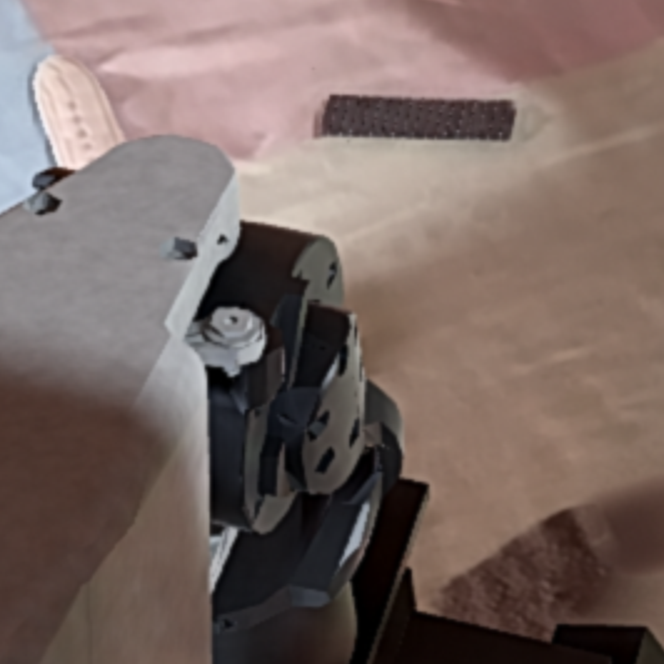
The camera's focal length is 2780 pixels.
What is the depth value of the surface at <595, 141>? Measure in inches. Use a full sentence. Looking through the camera, the surface at <595, 141> is about 36.9in away.
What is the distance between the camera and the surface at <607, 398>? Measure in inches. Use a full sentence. The surface at <607, 398> sits 34.6in from the camera.
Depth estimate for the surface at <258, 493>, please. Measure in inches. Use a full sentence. The distance between the lens and the surface at <258, 493> is 21.6in.
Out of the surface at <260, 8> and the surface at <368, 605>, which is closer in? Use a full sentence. From the camera's viewpoint, the closer of the surface at <260, 8> and the surface at <368, 605> is the surface at <368, 605>.
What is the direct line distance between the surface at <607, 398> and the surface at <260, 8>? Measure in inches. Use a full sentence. The vector from the surface at <607, 398> to the surface at <260, 8> has a length of 8.1in.
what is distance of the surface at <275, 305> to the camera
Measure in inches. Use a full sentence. Measured from the camera, the surface at <275, 305> is 21.0in away.
